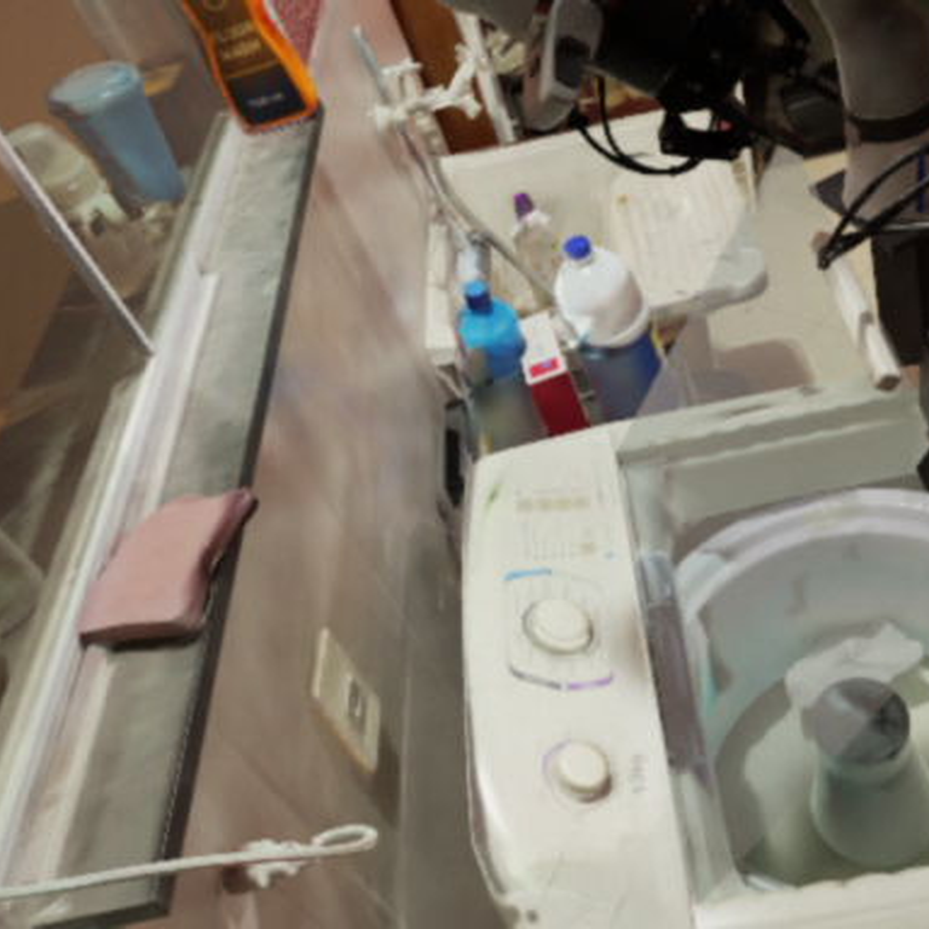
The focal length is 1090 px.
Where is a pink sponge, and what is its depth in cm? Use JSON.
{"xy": [168, 550], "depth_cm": 70.1}
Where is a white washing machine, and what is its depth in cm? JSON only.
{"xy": [630, 879], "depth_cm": 83.1}
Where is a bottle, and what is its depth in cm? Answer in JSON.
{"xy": [615, 376], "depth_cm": 132.0}
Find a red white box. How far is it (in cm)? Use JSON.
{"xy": [545, 349], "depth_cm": 133.2}
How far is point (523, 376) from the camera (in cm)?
134.8
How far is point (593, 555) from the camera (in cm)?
107.6
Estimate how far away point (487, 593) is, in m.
1.00
